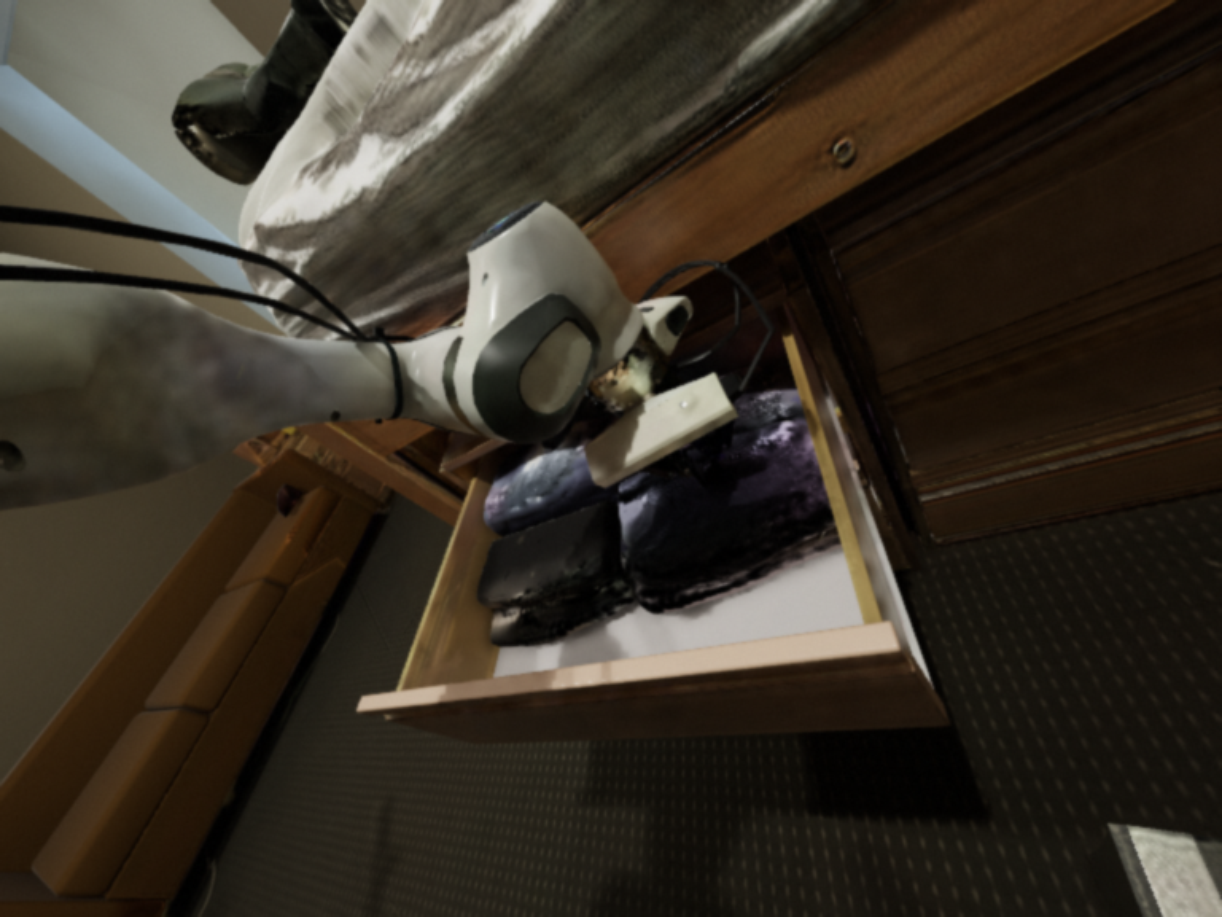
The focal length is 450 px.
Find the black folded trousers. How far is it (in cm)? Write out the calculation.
Pixel: (549, 559)
Edge pixels: (536, 525), (574, 631)
Apparent size = sqrt((574 - 536)^2 + (631 - 525)^2) = 113 px
Physical size: about 17.8 cm
Depth = focal length * physical size / apparent size = 450 * 17.8 / 113 = 70.9 cm
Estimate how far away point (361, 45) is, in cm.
42.2
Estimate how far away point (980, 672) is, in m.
0.80
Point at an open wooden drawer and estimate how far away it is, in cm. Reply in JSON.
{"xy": [694, 672], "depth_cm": 33.7}
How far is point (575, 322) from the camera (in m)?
0.33
